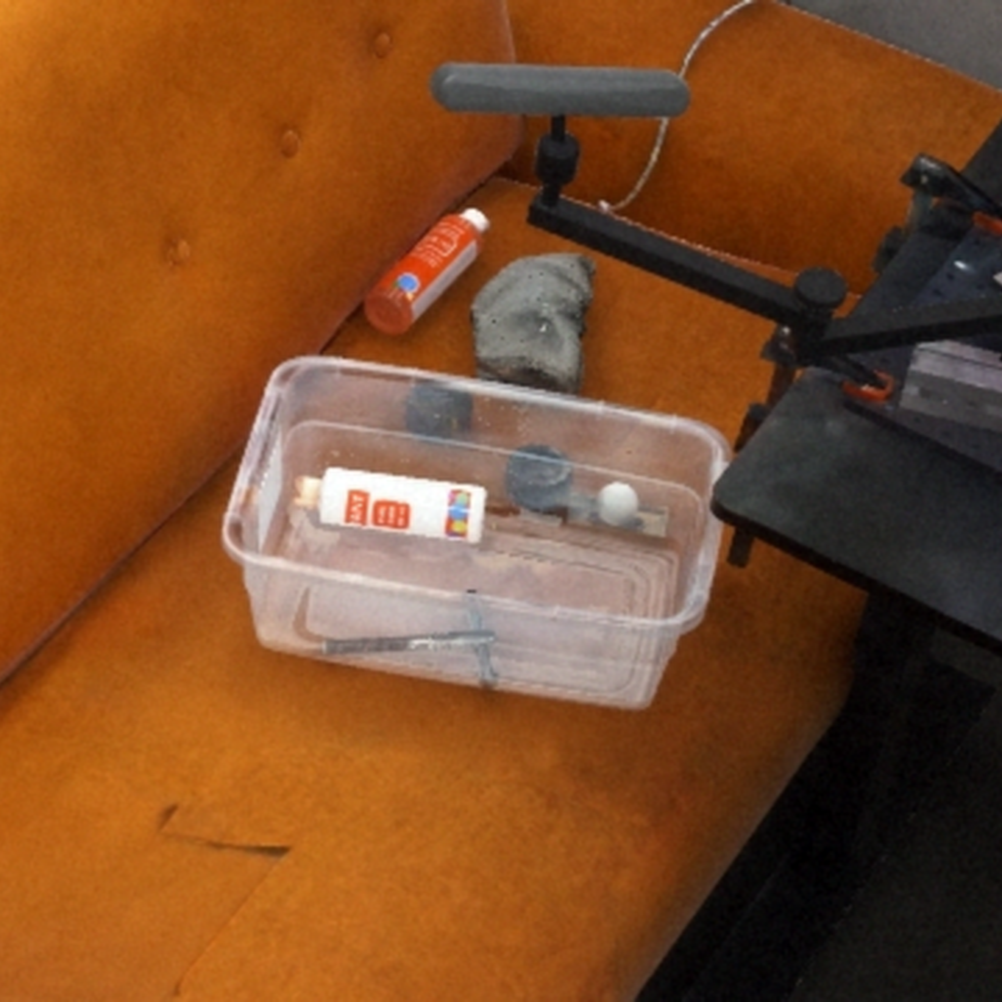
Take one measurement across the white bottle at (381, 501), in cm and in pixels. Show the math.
Actual span ≈ 14.3 cm
Edge pixels: (320, 494), (483, 515)
Span in pixels = sqrt((483 - 320)^2 + (515 - 494)^2) = 164 px
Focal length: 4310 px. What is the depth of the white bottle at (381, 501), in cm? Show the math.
Distance = focal length * actual span / span in pixels = 4310 * 14.3 / 164 = 375.8 cm
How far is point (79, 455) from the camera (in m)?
3.62
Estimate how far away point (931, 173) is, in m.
3.65
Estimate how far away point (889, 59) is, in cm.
407.5
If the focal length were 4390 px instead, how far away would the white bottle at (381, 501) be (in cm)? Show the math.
Distance = focal length * actual span / span in pixels = 4390 * 14.3 / 164 = 382.8 cm
